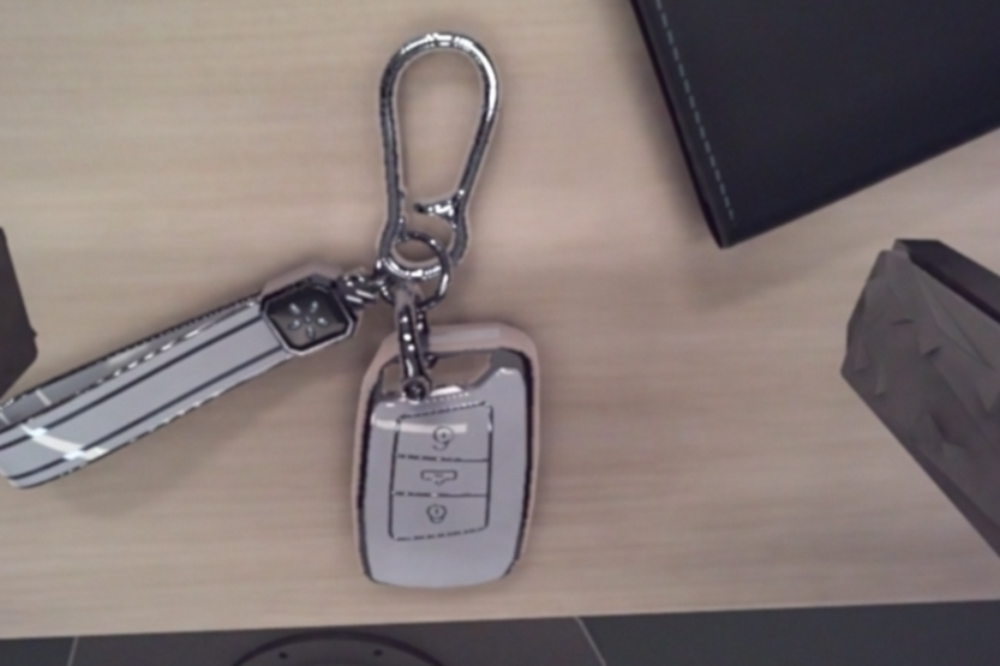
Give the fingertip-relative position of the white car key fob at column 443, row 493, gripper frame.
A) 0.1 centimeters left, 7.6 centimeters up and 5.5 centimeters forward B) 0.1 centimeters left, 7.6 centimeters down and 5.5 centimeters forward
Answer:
B
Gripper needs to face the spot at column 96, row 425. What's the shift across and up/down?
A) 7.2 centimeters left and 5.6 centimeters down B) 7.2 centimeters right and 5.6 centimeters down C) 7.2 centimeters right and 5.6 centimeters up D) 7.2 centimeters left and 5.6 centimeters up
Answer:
A
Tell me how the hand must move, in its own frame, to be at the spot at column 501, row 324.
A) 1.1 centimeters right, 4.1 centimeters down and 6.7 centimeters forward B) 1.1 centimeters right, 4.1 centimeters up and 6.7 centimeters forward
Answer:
A
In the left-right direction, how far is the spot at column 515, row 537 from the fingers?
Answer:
1.5 centimeters right.
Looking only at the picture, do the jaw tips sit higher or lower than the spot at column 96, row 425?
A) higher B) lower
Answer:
A
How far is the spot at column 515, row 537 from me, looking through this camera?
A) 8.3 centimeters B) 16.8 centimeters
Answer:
B
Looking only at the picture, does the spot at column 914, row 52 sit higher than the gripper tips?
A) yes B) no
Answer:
A
